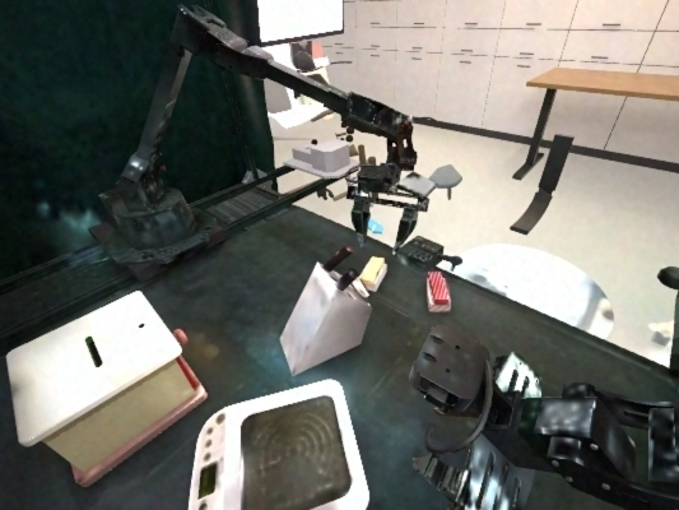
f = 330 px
The 3D distance between the striped block @ (441, 292) and the box @ (117, 358) comes to 464 mm.
The depth of the striped block @ (441, 292) exceeds that of the holder @ (319, 319) by 101 mm.
From the lens, the box @ (117, 358) is about 396 mm away.
The spot at (366, 185) is more remote from the camera than the spot at (298, 431) by 117 mm.
